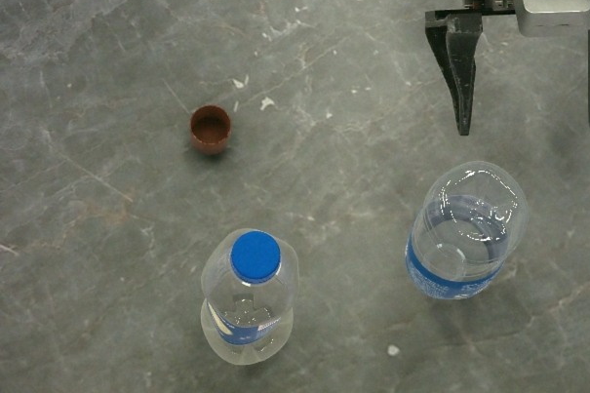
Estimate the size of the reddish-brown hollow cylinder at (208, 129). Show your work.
True size ≈ 3.0 cm
Endpoints: (190, 129), (231, 129)
Size in pixels = 231 - 190 = 41 px
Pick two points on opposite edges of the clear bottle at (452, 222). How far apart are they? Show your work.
True size ≈ 6.2 cm
Endpoints: (423, 202), (505, 260)
Size in pixels = sqrt((505 - 423)^2 + (260 - 202)^2) = 100 px
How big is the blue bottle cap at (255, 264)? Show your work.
True size ≈ 3.1 cm
Endpoints: (255, 231), (255, 283)
Size in pixels = 283 - 231 = 52 px
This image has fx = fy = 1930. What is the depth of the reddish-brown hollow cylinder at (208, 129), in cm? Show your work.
Depth = focal length * true size / size in pixels = 1930 * 3.0 / 41 = 141.2 cm
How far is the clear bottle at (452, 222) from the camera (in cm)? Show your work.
Depth = focal length * true size / size in pixels = 1930 * 6.2 / 100 = 119.7 cm
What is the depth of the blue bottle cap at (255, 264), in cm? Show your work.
Depth = focal length * true size / size in pixels = 1930 * 3.1 / 52 = 115.1 cm
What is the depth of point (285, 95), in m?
1.416
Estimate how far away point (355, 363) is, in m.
1.375
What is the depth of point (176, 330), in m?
1.368
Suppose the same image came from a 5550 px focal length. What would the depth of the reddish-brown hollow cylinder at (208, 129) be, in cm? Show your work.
Depth = focal length * true size / size in pixels = 5550 * 3.0 / 41 = 406.1 cm
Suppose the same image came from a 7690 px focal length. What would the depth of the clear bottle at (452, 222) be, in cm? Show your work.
Depth = focal length * true size / size in pixels = 7690 * 6.2 / 100 = 476.8 cm
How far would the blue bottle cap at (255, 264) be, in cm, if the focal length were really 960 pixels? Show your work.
Depth = focal length * true size / size in pixels = 960 * 3.1 / 52 = 57.2 cm
